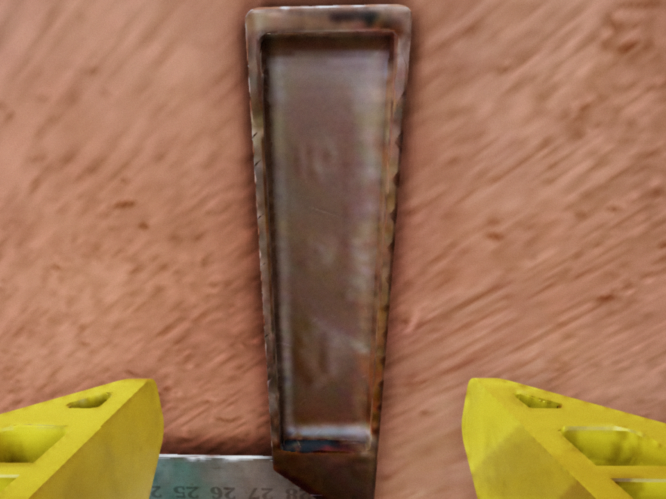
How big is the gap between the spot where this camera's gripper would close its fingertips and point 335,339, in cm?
1.7

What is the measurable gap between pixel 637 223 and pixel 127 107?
0.333 feet

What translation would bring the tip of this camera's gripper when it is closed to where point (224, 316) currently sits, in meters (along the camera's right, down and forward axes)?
(-0.020, -0.014, 0.018)

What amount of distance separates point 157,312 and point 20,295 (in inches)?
1.21

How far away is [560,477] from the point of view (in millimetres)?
62

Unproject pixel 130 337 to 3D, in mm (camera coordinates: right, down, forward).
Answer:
(-47, 21, 115)

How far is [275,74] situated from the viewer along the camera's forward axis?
0.08 metres

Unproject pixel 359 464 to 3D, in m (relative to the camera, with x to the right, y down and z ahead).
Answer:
(0.006, 0.052, 0.122)

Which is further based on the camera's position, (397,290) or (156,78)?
(397,290)

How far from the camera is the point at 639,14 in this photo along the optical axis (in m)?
0.09

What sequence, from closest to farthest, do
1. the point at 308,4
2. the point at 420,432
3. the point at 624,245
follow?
the point at 308,4 → the point at 624,245 → the point at 420,432

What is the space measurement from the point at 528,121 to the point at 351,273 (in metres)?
0.04

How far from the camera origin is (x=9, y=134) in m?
0.09

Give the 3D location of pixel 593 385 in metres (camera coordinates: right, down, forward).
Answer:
(0.062, 0.033, 0.126)

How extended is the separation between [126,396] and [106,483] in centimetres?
1.3

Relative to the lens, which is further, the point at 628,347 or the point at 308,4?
the point at 628,347

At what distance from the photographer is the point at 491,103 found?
9.3 centimetres

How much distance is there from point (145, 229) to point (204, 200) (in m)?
0.01

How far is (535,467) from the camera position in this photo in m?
0.07

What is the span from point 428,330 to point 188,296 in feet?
0.18

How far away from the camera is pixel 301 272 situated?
0.328ft

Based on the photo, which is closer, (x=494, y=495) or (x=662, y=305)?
(x=494, y=495)

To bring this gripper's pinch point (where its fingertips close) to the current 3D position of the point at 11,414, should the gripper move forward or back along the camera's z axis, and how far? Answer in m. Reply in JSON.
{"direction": "back", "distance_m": 0.022}

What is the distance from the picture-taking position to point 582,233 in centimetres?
10.6

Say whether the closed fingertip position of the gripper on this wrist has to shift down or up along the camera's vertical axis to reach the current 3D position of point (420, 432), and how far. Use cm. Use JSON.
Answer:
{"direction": "down", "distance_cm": 1.8}

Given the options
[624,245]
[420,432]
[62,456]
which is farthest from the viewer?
[420,432]

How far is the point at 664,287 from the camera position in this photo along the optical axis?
11.3cm
